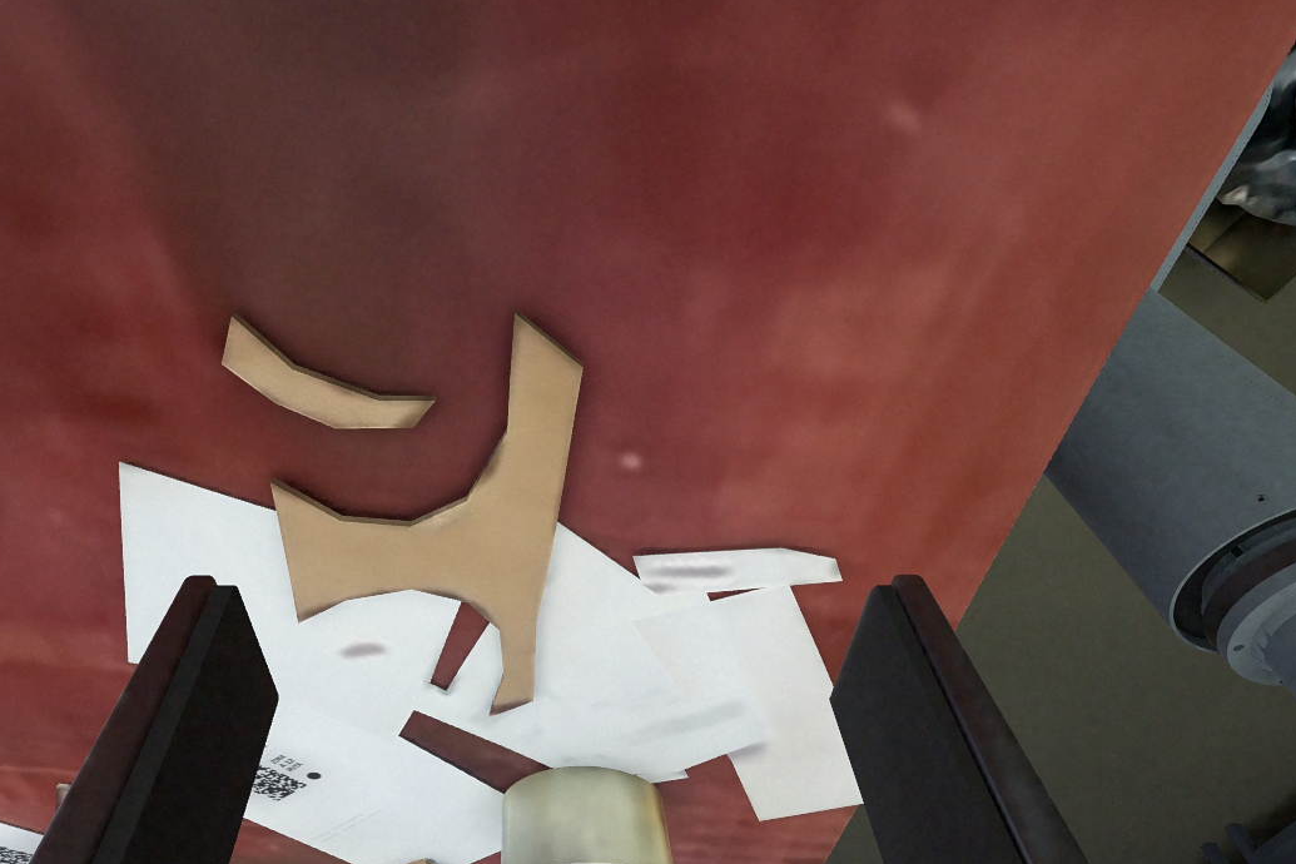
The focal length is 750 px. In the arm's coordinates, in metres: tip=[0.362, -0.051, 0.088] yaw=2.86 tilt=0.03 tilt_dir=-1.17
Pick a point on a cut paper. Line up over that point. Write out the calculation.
Cut paper: at (590, 676)
Where the gripper would land: (554, 253)
Gap right in the picture: about 0.019 m
Gap up in the picture: about -0.208 m
Picture right, in the arm's axes = (cos(yaw), sin(yaw)) = (cos(2.86), sin(2.86)) = (-0.961, 0.278)
Picture up, in the arm's axes = (-sin(yaw), cos(yaw)) = (-0.278, -0.961)
Move = gap right * picture right + gap up * picture up = 0.019 * (-0.961, 0.278) + (-0.208) * (-0.278, -0.961) = (0.040, 0.205) m
New position = tip + move = (0.362, -0.051) + (0.040, 0.205) = (0.402, 0.154) m
Length of the move = sqrt(0.040^2 + 0.205^2) = 0.209 m
Already lined up (within 0.02 m)? 0.209 >= 0.02, so no
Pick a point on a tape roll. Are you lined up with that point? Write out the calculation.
Tape roll: at (594, 815)
Where the gripper would land: (554, 253)
Gap right in the picture: about 0.023 m
Gap up in the picture: about -0.284 m
Picture right, in the arm's axes = (cos(yaw), sin(yaw)) = (cos(2.86), sin(2.86)) = (-0.961, 0.278)
Picture up, in the arm's axes = (-sin(yaw), cos(yaw)) = (-0.278, -0.961)
Move = gap right * picture right + gap up * picture up = 0.023 * (-0.961, 0.278) + (-0.284) * (-0.278, -0.961) = (0.057, 0.279) m
New position = tip + move = (0.362, -0.051) + (0.057, 0.279) = (0.419, 0.228) m
Length of the move = sqrt(0.057^2 + 0.279^2) = 0.285 m
Lined up (within 0.02 m)? 0.285 >= 0.02, so no
